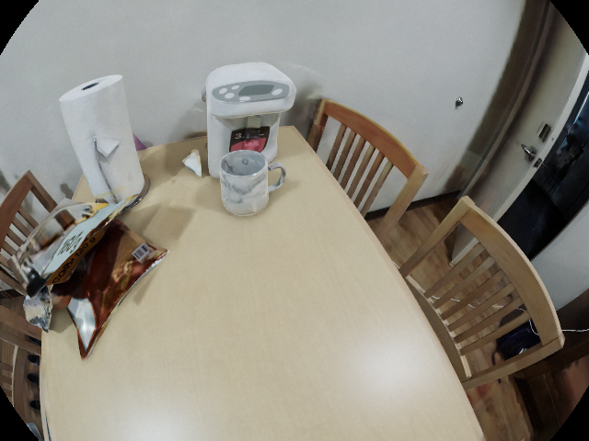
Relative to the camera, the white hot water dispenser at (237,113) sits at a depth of 0.393 meters.
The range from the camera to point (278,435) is 0.223 meters.
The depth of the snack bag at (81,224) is 0.299 meters.
